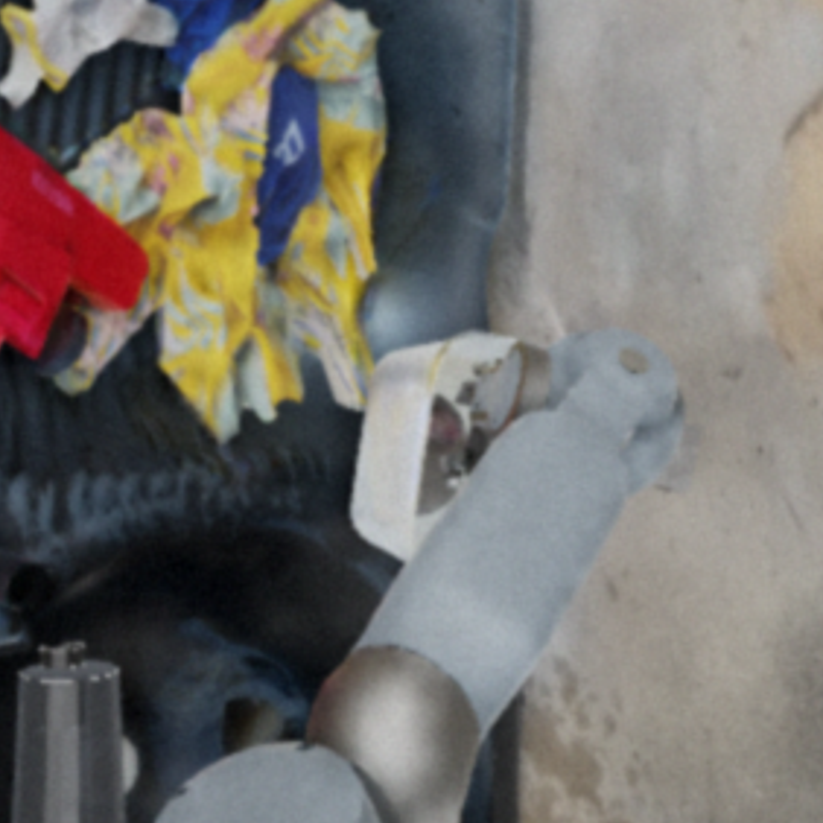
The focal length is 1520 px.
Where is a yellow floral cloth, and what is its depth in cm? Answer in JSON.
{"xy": [188, 240], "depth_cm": 118.3}
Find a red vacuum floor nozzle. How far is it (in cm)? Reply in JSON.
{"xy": [33, 211], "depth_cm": 104.5}
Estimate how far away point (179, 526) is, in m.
1.097
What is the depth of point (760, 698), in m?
0.957
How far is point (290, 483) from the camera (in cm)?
113.3
